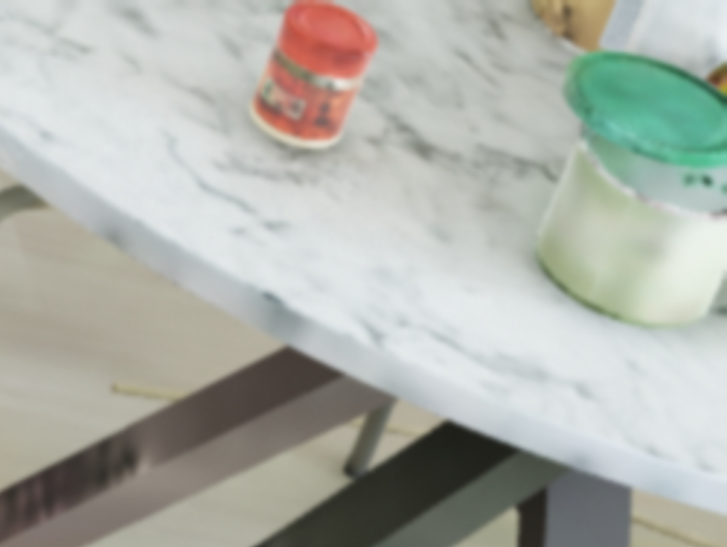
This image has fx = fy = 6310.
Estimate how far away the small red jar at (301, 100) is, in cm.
285.6
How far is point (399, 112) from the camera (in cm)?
288.8
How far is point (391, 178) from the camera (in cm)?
283.7
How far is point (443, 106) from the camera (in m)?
2.90
